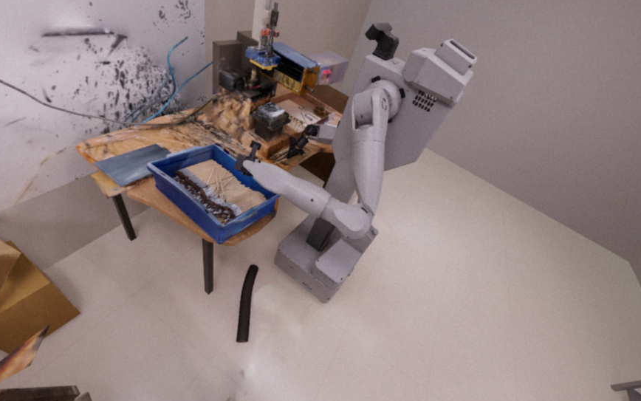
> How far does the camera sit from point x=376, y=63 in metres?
0.98 m.
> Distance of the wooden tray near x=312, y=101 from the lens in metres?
2.17 m.
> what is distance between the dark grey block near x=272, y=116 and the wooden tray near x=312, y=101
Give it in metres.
0.91 m.
